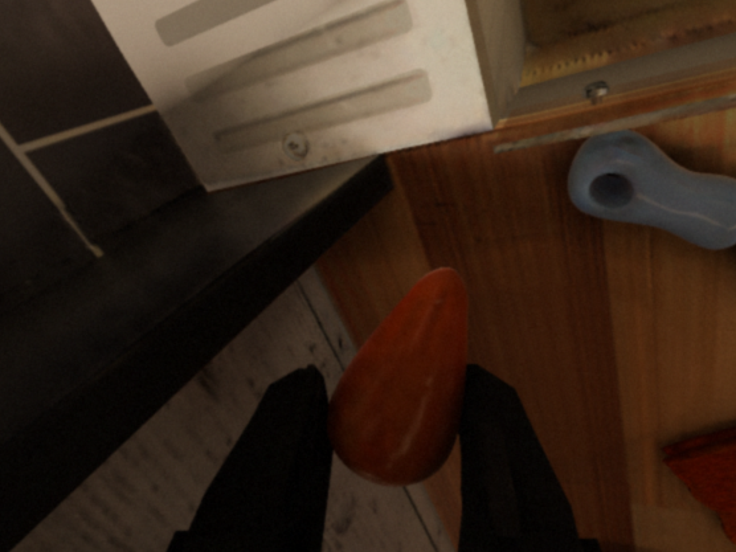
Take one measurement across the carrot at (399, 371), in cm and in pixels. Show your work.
Actual span ≈ 4.3 cm
Opposite edges: (385, 485), (410, 288)
Apparent span = √((410 - 385)² + (485 - 288)²) = 199 px
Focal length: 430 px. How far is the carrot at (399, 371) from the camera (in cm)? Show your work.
Distance = focal length × actual span / apparent span = 430 × 4.3 / 199 = 9.3 cm
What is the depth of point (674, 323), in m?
0.141
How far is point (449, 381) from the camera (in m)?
0.092
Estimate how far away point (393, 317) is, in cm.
9.4
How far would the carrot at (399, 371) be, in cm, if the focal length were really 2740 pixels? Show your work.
Distance = focal length × actual span / apparent span = 2740 × 4.3 / 199 = 59.2 cm
